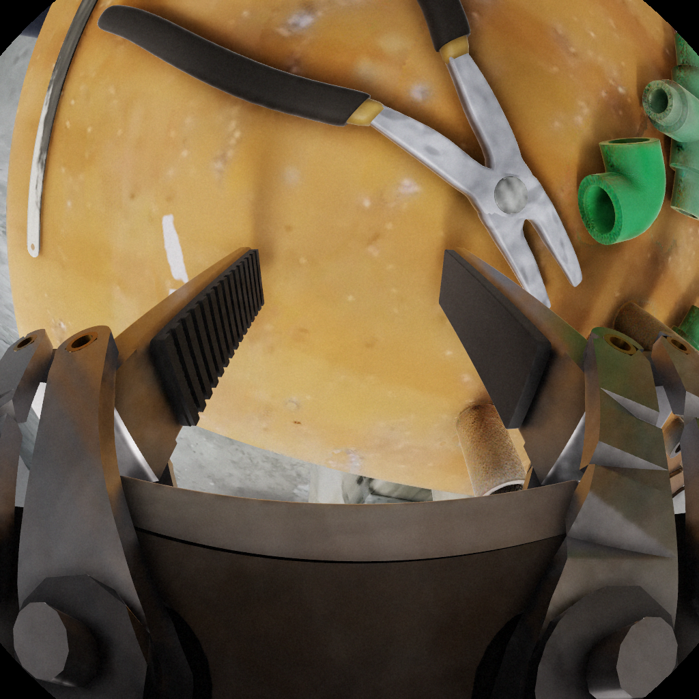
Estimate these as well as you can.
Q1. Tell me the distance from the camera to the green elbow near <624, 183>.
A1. 7 cm

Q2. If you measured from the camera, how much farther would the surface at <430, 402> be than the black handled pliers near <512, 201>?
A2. 6 cm

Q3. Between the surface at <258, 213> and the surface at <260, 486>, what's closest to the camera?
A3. The surface at <258, 213>

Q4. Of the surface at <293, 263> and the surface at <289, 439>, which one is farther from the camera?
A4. The surface at <289, 439>

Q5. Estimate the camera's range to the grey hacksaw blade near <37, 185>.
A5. 8 cm

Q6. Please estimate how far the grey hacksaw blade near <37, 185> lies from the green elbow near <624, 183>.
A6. 25 cm

